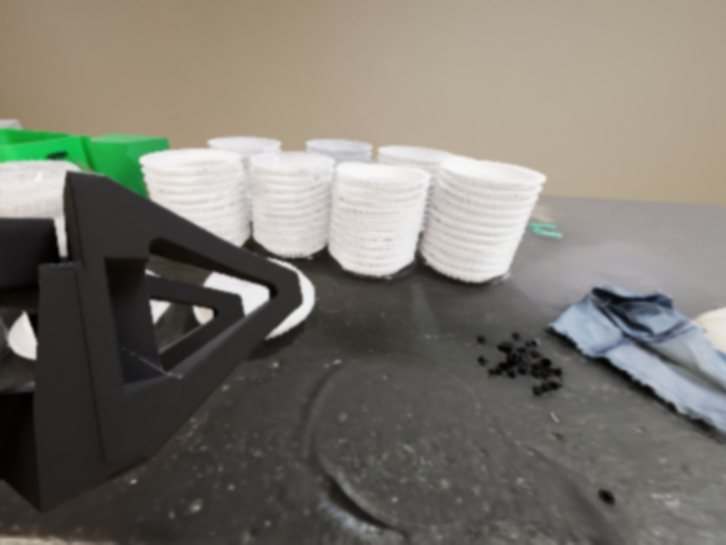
What's the distance to the blue denim rag @ x=655, y=367 from the camera position?
=> 41.6 cm
What's the distance to the surface at x=96, y=314 from the camera position?
=> 5.5 cm
What's the distance to the surface at x=636, y=305 from the camera position?
=> 47.9 cm
What's the distance to the surface at x=161, y=247 from the camera position?
=> 7.7 cm
What's the distance to the surface at x=666, y=300 from the camera position?
=> 45.9 cm
